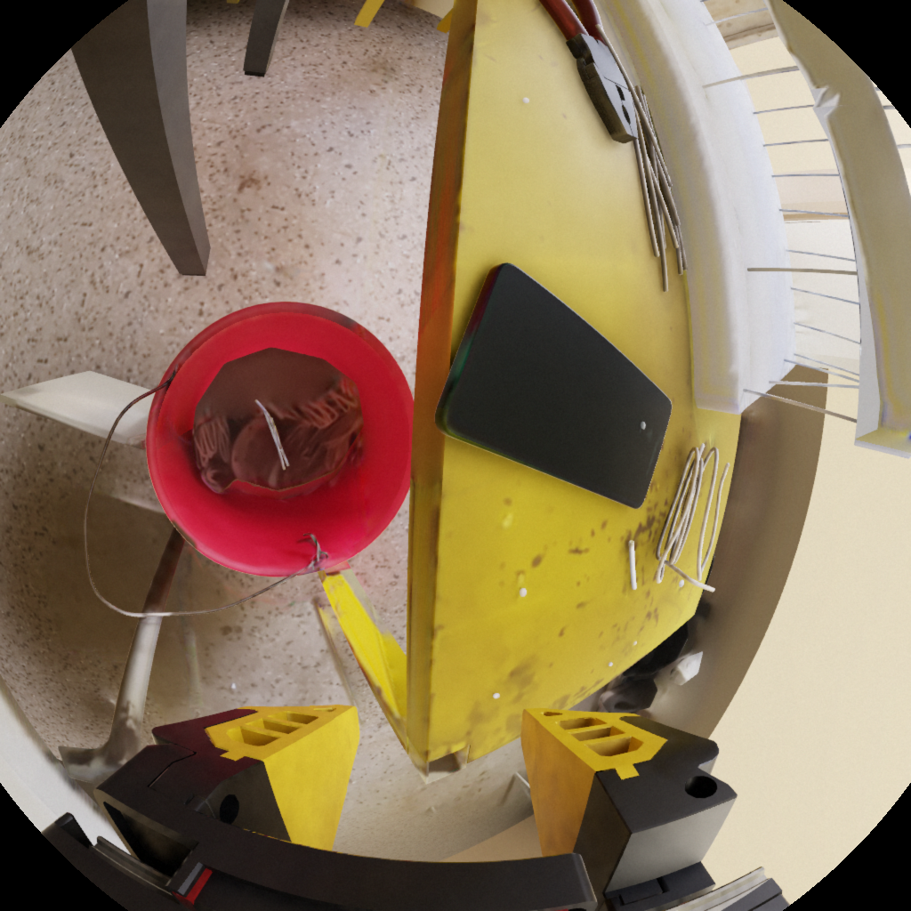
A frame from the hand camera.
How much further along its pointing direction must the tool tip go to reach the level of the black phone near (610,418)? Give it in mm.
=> 65 millimetres from the fingertips.
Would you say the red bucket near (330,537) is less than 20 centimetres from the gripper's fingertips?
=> no
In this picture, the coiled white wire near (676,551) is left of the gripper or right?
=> Looks like right.
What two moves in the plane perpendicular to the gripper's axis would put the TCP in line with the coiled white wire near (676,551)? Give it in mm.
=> The gripper should go 149 millimetres right and 31 millimetres up.
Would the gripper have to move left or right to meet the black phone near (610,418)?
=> Right, as far as I can tell.
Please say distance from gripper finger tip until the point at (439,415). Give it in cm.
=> Something like 10.3 centimetres.
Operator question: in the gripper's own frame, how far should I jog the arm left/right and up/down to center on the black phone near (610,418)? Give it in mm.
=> In the gripper's frame, pointing the fingers straight at the black phone near (610,418) calls for a shift of 79 millimetres right and 108 millimetres up.
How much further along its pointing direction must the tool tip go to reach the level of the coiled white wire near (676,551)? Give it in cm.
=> Around 11.4 centimetres forward.
